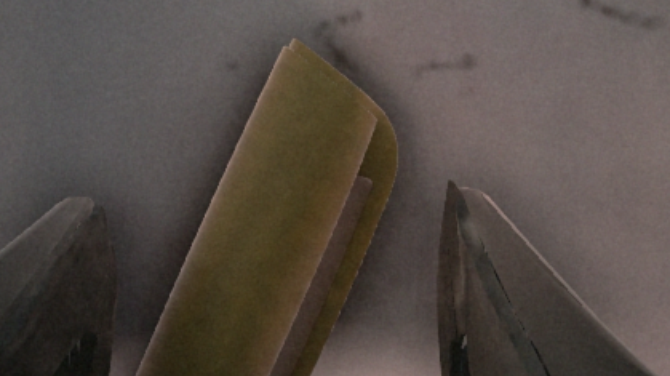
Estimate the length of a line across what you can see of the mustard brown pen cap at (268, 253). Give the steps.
Physical size ≈ 1.8 cm
Edge pixels: (201, 224), (349, 289)
Apparent size = √((349 - 201)² + (289 - 224)²) = 162 px
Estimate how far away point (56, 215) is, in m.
0.093
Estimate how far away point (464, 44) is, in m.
0.109
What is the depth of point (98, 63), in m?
0.109
